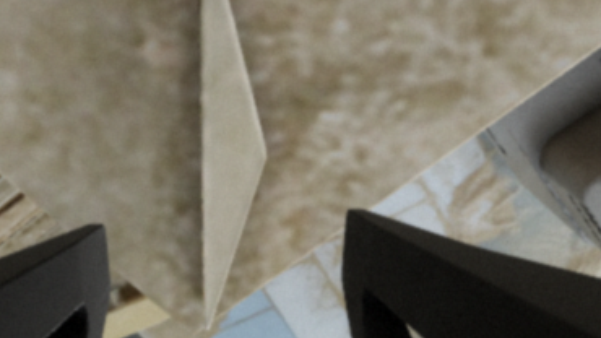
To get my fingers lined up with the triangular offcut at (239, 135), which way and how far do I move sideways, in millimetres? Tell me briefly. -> Looks like 3 millimetres to the right.
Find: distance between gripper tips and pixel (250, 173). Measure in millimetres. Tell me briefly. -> About 28 millimetres straight-line.
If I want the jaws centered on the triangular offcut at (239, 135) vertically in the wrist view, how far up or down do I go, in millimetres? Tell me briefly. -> 11 millimetres up relative to the gripper axis.
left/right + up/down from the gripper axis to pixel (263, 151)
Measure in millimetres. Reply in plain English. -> 8 millimetres to the right and 7 millimetres up in the gripper's frame.
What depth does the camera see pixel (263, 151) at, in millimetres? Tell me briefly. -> Pixel (263, 151) sits about 120 millimetres away.
